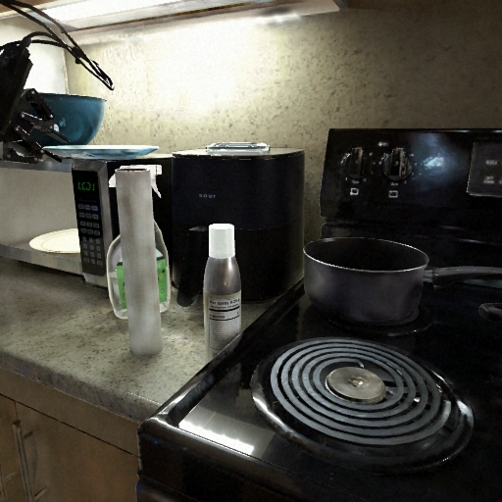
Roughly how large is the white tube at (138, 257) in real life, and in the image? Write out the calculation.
Physical size ~ 28.2 cm
Endpoints: (132, 168), (145, 356)
Size in pixels = sqrt((145 - 132)**2 + (356 - 168)**2) = 188 px
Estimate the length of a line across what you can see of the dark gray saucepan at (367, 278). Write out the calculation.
Physical size ~ 22.5 cm
Endpoints: (303, 278), (463, 278)
Size in pixels = 463 - 303 = 160 px
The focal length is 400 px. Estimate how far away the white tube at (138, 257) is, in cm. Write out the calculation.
Distance = focal length * physical size / size in pixels = 400 * 28.2 / 188 = 60.0 cm
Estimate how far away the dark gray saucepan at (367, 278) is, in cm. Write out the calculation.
Distance = focal length * physical size / size in pixels = 400 * 22.5 / 160 = 56.2 cm
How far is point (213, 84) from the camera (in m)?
1.010
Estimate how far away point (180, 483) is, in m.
0.356
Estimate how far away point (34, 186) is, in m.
1.098
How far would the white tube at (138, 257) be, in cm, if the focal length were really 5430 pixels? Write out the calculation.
Distance = focal length * physical size / size in pixels = 5430 * 28.2 / 188 = 814.5 cm
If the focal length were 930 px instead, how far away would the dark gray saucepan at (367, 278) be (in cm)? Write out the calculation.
Distance = focal length * physical size / size in pixels = 930 * 22.5 / 160 = 130.8 cm
